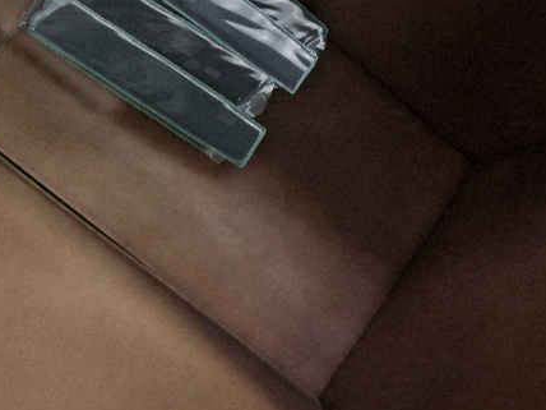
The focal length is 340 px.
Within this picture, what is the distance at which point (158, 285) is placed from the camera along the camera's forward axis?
38.4 cm

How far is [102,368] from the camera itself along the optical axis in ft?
0.653

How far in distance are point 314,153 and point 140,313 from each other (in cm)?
26.5

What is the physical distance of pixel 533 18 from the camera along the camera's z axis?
25.4 cm

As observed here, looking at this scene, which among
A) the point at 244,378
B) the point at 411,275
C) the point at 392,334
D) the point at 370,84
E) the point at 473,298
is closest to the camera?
the point at 473,298

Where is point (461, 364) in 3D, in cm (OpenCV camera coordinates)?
(13.7, 11.6, 24.7)

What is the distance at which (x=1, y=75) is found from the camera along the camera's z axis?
1.362 ft

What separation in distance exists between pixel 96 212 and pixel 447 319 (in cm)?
38.3

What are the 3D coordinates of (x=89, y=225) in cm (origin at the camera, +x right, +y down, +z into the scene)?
(-21.3, 2.3, 41.4)

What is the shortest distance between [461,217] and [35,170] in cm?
49.4

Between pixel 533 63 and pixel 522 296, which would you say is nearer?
pixel 522 296

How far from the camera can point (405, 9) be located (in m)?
0.329

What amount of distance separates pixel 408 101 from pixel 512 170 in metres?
0.150

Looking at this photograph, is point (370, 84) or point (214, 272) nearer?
point (214, 272)

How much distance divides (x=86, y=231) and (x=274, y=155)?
0.754ft

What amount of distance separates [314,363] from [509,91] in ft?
1.182

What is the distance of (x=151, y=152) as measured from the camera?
419 millimetres

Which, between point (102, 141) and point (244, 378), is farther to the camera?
point (102, 141)

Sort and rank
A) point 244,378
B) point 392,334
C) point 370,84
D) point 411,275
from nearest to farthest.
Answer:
point 244,378
point 392,334
point 411,275
point 370,84

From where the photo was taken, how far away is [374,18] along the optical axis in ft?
1.201

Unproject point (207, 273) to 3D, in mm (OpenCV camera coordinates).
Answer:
(-76, 80, 411)

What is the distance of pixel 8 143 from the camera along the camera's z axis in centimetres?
40.9

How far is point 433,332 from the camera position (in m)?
0.299
